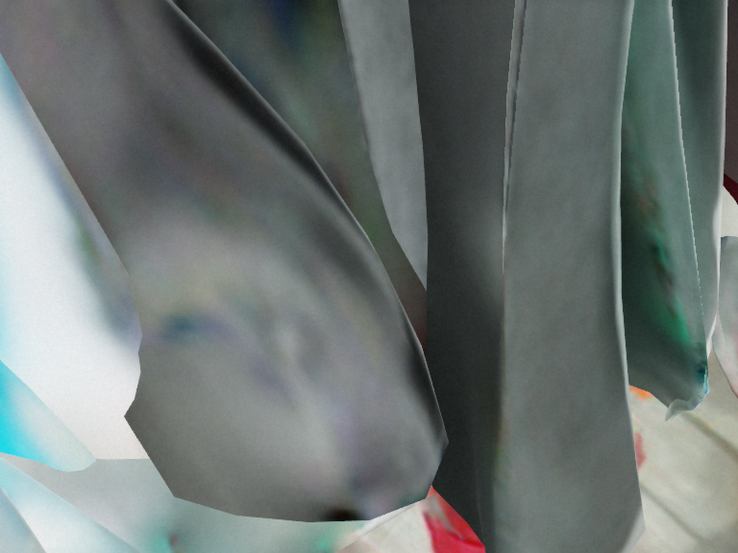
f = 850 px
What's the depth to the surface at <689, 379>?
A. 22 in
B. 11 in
B.
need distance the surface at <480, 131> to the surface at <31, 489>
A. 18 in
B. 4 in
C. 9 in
C.
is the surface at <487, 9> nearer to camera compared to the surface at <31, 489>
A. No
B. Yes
B.
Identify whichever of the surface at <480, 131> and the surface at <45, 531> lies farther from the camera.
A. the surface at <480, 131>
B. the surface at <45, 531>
B.
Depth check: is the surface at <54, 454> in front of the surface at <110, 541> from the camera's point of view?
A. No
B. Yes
B.
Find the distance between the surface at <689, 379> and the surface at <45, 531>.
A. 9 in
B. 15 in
A.
